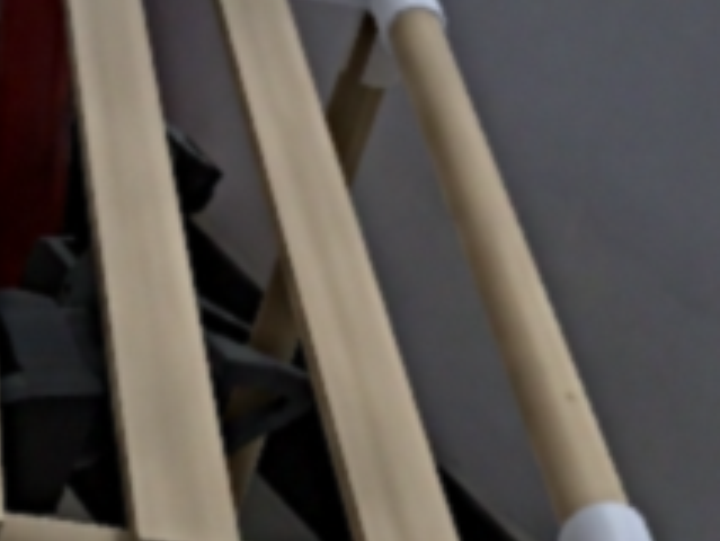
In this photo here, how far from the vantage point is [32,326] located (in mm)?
785

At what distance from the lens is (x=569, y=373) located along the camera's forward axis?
2.003 ft

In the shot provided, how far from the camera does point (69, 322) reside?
0.80 meters

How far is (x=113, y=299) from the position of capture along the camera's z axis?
56.2 centimetres

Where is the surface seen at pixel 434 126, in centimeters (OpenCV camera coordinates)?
(2.2, -4.3, 71.5)

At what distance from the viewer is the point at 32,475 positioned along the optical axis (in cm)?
78.5

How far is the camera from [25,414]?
76.6cm

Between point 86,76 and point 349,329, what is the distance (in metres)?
0.12

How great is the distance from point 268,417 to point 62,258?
10.0cm

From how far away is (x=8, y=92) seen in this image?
1365mm

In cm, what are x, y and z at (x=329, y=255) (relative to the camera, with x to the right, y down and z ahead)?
(-0.8, -0.4, 61.0)

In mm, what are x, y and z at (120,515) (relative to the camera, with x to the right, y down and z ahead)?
(-83, 84, 809)

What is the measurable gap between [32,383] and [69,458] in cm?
3.8

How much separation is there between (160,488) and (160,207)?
0.384ft

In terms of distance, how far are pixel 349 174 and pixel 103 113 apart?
0.21 m

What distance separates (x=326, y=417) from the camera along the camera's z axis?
21.81 inches

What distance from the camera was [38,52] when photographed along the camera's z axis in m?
1.36
